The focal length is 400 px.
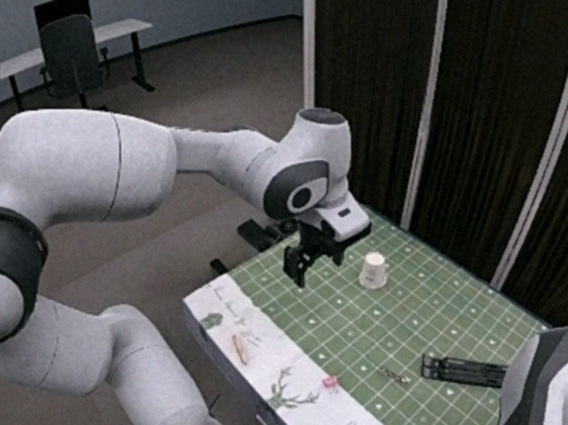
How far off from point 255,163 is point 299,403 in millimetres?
582

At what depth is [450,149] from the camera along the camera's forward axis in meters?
1.362

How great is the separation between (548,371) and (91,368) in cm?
45.6

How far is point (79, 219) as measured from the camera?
1.133ft

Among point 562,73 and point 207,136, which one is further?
point 562,73

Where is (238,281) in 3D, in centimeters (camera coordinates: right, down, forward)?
(-13.2, 19.6, 113.7)

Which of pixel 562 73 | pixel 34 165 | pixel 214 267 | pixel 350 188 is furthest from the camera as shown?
pixel 214 267

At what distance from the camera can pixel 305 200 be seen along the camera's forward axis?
541mm

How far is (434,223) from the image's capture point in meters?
1.551

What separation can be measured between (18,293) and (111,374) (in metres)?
0.297

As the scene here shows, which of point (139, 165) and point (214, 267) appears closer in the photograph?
point (139, 165)

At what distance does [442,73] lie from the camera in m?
1.272

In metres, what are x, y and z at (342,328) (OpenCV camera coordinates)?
(0.148, 0.296, 0.994)

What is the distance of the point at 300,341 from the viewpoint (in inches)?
38.14

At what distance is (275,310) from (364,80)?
865 mm

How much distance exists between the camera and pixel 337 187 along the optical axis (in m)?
0.602

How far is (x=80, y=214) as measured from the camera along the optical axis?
33.9 centimetres
